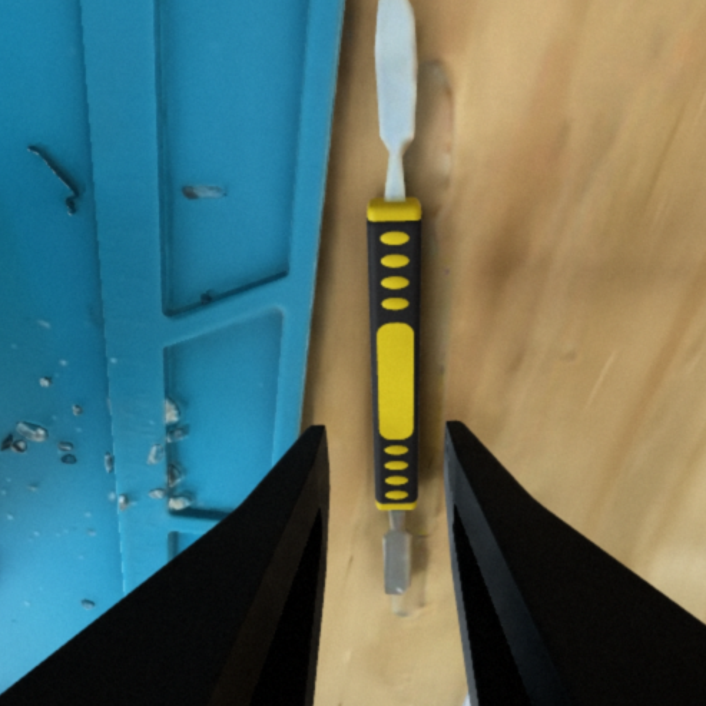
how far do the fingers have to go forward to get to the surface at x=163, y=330 Estimated 23 mm.
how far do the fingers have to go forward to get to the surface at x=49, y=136 Estimated 25 mm.
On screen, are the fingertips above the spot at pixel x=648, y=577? Yes.
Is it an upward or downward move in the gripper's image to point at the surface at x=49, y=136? Go up.
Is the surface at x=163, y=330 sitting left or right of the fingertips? I'd say left.
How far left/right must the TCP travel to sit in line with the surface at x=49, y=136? Roughly 62 mm to the left.
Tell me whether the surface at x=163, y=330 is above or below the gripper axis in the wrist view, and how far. A correction of 13 mm up.
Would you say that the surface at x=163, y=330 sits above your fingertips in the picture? Yes.
